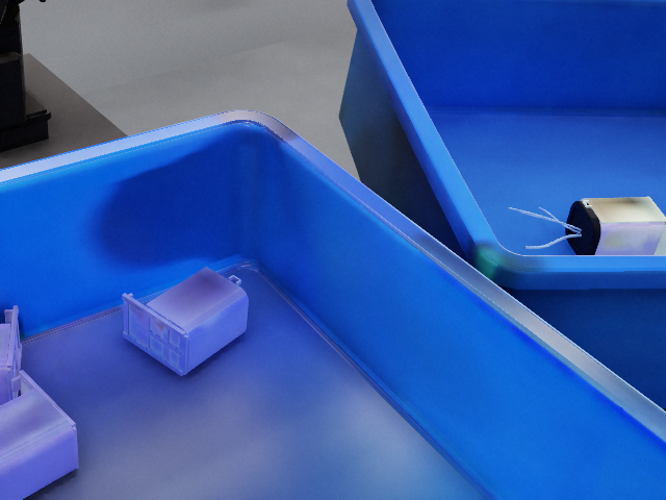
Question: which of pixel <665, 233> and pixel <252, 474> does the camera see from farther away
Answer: pixel <665, 233>

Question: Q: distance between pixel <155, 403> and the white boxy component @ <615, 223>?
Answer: 256 millimeters

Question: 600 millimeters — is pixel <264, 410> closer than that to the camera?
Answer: yes

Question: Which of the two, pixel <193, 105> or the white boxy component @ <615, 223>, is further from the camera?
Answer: pixel <193, 105>

